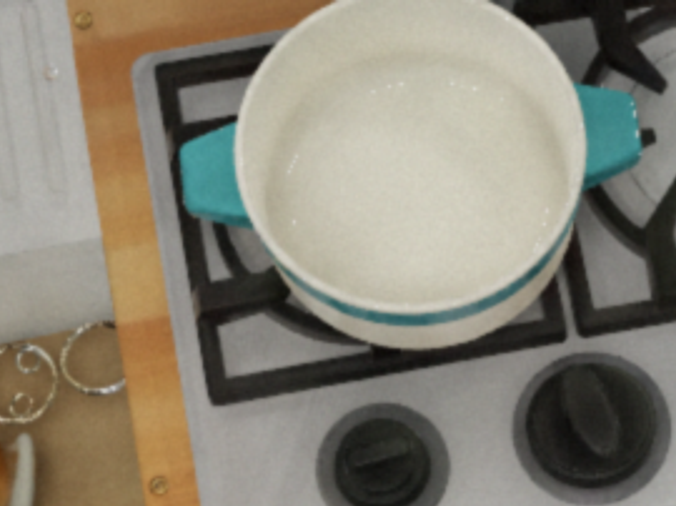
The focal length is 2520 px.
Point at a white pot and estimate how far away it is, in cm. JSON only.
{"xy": [409, 154], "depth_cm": 94.6}
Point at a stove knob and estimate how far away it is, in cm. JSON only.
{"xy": [564, 417], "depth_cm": 93.4}
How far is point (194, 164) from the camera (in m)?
0.887
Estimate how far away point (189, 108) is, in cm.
97.6
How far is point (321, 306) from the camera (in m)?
0.900
